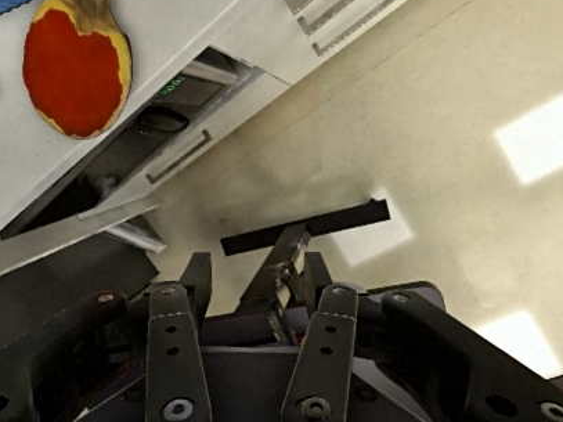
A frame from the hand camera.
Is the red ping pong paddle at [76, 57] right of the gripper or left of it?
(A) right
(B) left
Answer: B
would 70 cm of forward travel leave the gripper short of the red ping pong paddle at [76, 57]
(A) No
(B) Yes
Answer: A
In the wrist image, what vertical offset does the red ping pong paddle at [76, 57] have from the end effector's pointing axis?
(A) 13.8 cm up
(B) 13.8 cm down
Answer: A
